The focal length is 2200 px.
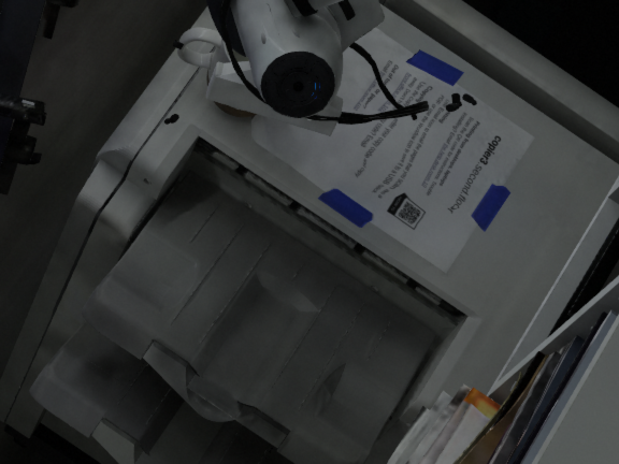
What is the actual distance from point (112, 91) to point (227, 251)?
3.697 ft

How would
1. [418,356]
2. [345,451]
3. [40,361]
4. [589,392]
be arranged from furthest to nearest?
[40,361] → [418,356] → [345,451] → [589,392]

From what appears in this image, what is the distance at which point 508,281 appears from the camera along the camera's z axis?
98.47 inches

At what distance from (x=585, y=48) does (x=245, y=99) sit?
1.906 ft

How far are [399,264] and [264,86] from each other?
0.52 meters

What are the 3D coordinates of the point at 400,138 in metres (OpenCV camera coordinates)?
(0.104, -0.108, 2.534)

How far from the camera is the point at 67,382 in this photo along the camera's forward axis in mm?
2407

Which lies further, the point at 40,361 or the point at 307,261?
the point at 40,361

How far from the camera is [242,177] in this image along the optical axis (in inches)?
99.59

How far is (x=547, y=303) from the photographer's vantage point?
205.1 centimetres

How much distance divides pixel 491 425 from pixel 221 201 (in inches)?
28.36

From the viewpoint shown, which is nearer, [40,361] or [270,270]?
[270,270]

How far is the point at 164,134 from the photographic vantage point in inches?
96.91

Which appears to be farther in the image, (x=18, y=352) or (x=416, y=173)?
(x=18, y=352)

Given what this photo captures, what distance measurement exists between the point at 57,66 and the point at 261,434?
134.9 cm

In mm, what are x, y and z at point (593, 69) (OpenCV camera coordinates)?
(337, -193, 2614)

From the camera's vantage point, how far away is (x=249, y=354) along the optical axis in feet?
7.95

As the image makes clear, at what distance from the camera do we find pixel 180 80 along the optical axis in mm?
2492

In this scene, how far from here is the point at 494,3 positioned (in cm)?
261.4

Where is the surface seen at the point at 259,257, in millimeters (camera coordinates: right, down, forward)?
(-57, 29, 2518)

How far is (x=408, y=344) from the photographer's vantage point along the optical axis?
2.53 metres

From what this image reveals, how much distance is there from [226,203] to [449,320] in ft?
0.96

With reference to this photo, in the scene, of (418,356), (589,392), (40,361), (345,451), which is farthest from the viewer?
(40,361)
